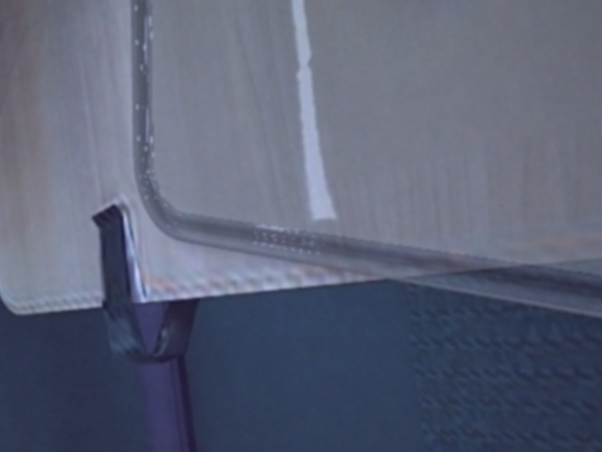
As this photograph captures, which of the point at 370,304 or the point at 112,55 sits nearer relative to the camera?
the point at 112,55

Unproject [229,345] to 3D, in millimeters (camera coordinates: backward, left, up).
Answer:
(-1461, 98, -163)

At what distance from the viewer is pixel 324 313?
131.5 centimetres

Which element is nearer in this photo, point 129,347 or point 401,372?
point 129,347

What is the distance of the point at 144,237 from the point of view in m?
0.43

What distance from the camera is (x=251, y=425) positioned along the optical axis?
4.718 ft

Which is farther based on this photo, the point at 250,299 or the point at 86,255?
the point at 250,299

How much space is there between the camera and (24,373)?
6.242ft

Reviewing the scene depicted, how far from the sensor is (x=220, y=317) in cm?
147.0

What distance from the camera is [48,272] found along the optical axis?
1.621ft

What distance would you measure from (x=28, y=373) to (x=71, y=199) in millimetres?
1491

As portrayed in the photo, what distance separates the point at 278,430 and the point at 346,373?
0.16 meters

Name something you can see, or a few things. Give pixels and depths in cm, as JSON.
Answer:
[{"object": "table clamp", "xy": [169, 349], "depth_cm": 45.6}]

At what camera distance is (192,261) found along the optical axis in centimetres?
41.1

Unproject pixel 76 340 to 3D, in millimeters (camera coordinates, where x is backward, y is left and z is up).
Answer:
(-1760, 366, -186)

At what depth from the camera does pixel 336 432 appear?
131.6 cm

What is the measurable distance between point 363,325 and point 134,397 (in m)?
0.52

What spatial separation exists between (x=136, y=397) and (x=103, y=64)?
4.109 ft
